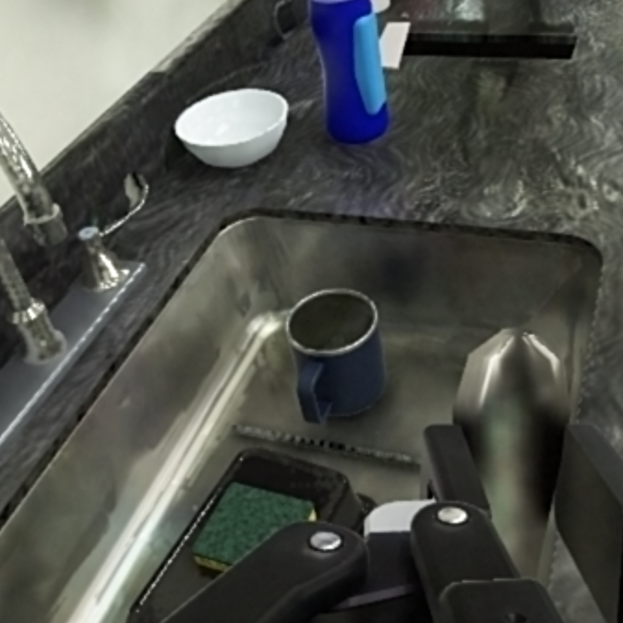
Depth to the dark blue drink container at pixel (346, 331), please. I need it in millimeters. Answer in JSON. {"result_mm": 884}
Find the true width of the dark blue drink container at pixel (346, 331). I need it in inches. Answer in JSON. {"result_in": 3.4}
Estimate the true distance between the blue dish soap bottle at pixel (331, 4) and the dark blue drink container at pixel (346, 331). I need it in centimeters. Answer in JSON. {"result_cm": 34.3}
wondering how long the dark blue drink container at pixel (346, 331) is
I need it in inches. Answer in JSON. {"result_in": 5.0}
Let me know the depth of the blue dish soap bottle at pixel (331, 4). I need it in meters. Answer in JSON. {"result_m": 0.887}
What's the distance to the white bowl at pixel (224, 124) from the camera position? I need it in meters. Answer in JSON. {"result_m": 1.025}
